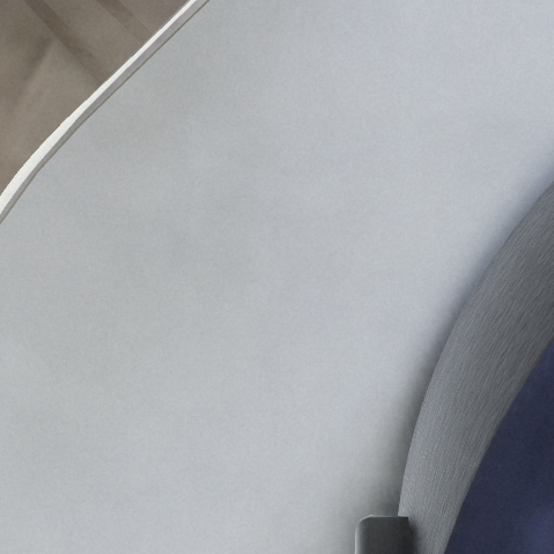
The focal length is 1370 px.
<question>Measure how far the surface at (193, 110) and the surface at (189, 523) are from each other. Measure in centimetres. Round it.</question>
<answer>The surface at (193, 110) and the surface at (189, 523) are 5 cm apart.</answer>
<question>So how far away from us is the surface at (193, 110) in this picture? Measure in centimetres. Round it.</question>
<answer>Seen from the camera, the surface at (193, 110) lies at a depth of 17 cm.</answer>
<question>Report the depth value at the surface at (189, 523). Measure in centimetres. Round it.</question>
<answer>Looking through the camera, the surface at (189, 523) is about 18 cm away.</answer>
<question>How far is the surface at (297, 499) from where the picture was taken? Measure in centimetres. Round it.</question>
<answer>The camera is separated from the surface at (297, 499) by 18 cm.</answer>
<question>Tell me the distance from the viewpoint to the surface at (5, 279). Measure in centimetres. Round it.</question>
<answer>Along the camera's viewing axis, the surface at (5, 279) is 18 cm out.</answer>
